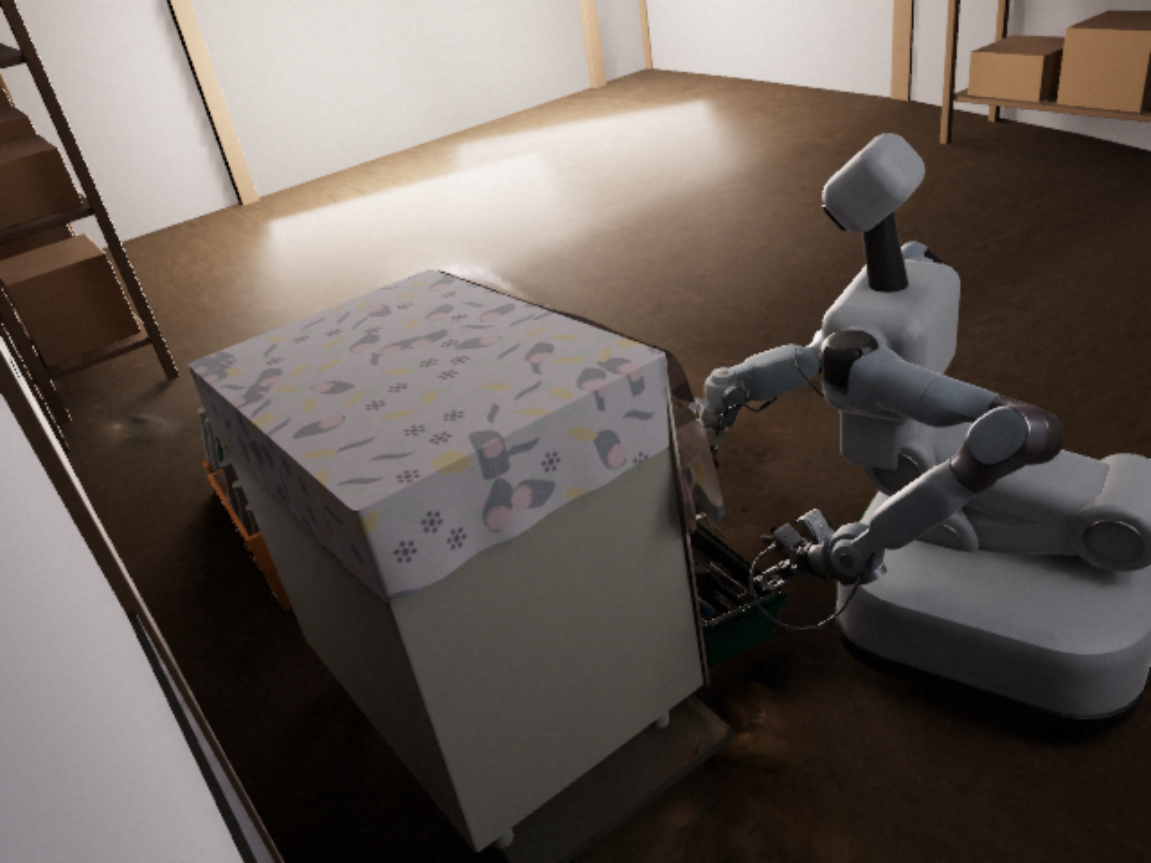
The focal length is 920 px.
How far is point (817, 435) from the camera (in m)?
2.806
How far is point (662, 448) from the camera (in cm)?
154.7
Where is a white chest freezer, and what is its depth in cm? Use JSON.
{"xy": [529, 567], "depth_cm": 146.7}
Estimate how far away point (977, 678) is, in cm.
181.2
